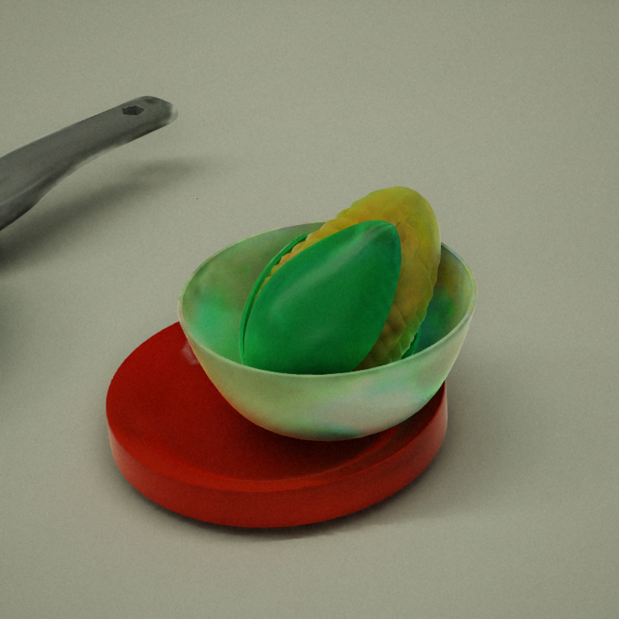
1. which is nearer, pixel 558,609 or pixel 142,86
Pixel 558,609
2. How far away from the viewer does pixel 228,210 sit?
0.657 m
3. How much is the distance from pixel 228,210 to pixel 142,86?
0.110 m
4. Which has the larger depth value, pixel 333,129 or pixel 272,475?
Pixel 333,129
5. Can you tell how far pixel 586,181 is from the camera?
0.658 m
